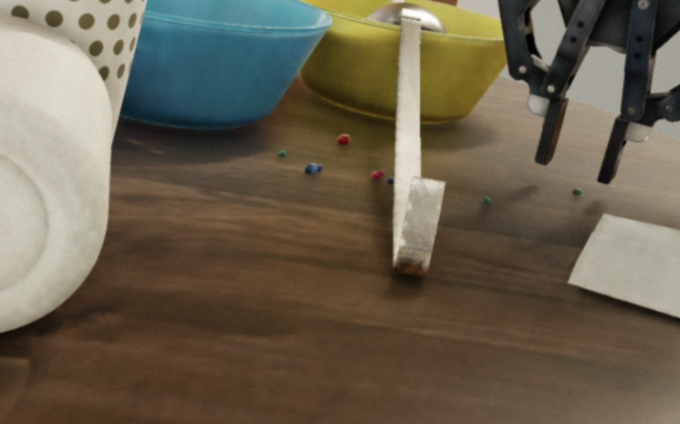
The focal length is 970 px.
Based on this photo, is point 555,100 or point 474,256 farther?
point 555,100

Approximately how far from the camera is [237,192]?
1.497 feet

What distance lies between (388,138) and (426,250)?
8.87 inches

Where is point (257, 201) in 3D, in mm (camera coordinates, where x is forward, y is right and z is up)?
(450, -38, 5)

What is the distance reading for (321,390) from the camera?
0.300 m

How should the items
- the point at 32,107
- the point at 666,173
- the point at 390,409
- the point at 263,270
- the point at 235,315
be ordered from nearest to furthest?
the point at 32,107 → the point at 390,409 → the point at 235,315 → the point at 263,270 → the point at 666,173

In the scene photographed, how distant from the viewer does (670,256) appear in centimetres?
47.2

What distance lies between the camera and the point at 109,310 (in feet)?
1.058

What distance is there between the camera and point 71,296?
0.326 metres

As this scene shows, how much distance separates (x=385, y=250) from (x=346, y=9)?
1.195 feet

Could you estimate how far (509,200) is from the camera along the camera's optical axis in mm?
527

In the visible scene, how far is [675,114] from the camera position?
1.690 feet

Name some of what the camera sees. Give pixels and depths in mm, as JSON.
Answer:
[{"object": "white mug", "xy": [21, 136], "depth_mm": 261}, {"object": "ladle", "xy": [417, 222], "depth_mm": 385}, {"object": "white napkin", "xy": [610, 263], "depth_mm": 451}]

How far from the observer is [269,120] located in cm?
59.1

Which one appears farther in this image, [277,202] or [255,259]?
[277,202]

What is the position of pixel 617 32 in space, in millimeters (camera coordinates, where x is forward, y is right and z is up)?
(519, 148, 96)

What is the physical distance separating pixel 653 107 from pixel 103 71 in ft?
0.986

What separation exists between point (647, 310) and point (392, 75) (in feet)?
0.846
